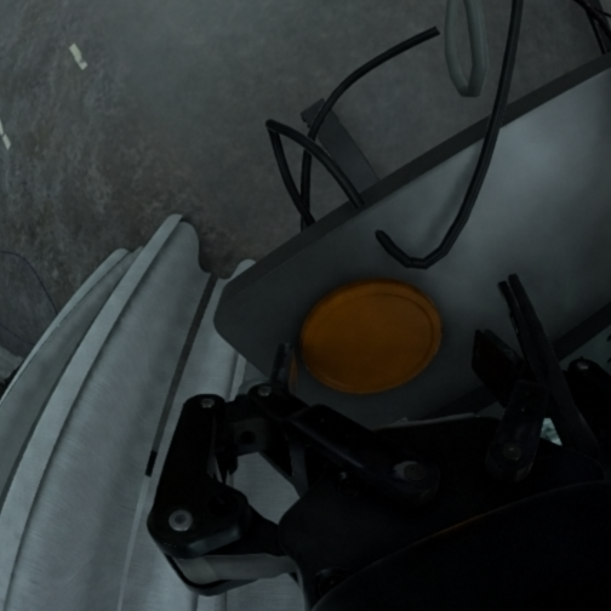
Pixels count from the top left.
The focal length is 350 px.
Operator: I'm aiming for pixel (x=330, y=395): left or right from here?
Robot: left
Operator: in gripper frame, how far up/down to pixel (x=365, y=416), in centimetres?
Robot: down: 6
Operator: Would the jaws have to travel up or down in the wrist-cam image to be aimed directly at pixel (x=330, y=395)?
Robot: down
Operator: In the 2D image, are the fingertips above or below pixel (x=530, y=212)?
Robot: below
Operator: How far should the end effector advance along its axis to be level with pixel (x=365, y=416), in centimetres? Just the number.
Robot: 2
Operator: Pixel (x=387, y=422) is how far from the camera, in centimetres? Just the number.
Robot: 21
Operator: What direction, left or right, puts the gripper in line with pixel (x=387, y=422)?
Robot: right
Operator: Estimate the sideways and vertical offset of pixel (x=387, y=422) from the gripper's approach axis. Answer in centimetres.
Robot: right: 1, down: 6
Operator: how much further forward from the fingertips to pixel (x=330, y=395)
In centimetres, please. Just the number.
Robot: 1
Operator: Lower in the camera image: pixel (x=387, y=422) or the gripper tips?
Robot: pixel (x=387, y=422)
